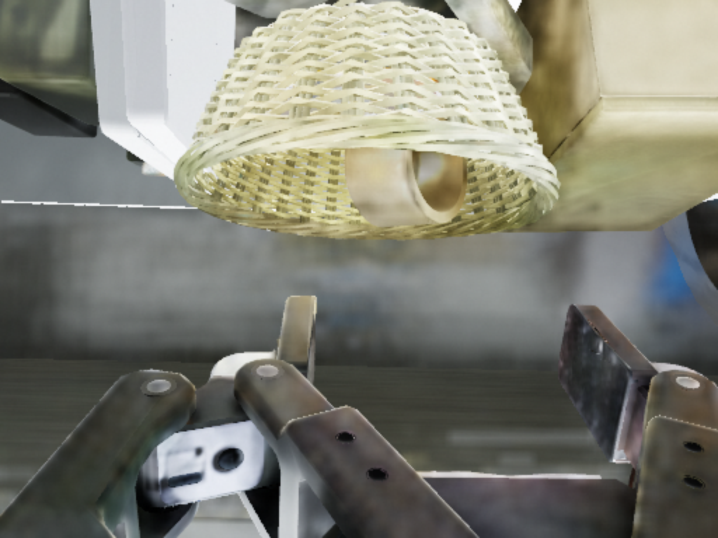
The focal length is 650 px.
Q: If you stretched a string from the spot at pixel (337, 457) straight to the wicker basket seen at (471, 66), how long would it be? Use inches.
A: 6.9in
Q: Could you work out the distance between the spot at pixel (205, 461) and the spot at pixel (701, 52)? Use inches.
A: 9.2in
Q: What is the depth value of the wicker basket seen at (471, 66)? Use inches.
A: 9.0in
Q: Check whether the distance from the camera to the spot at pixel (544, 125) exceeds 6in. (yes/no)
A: Yes
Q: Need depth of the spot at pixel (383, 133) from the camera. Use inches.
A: 7.7in
